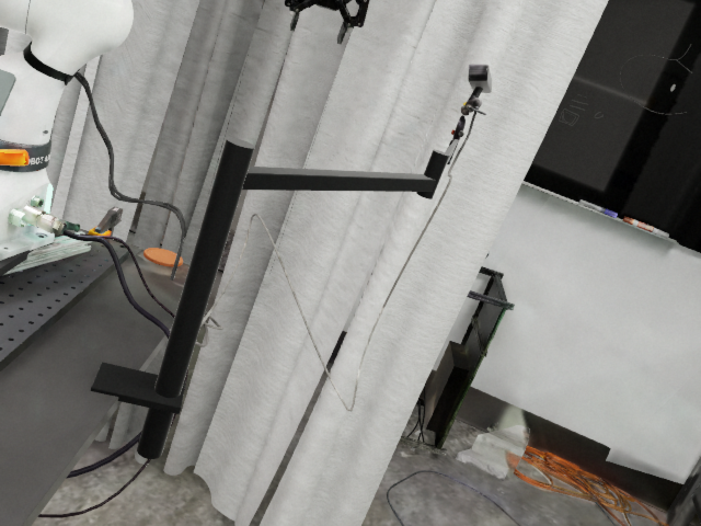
Looking at point (x=248, y=496) and the orange lid at (x=167, y=256), the one further back is point (x=248, y=496).
A straight line from point (x=470, y=3) to the orange lid at (x=167, y=256) would be 0.83 meters long.
A string stretched from point (x=187, y=6) to point (x=256, y=321) would measure 0.79 meters.
From where the picture was taken, point (x=470, y=3) is about 1.49 meters away.
The range from the camera to point (x=347, y=401) is 1.61 meters.
The vector from point (x=248, y=496) to point (x=347, y=401) has a length of 0.44 meters.
From where the picture was taken, point (x=187, y=6) is about 1.63 meters away.
Relative to point (x=23, y=322), point (x=256, y=321) is further back by 0.97 meters.
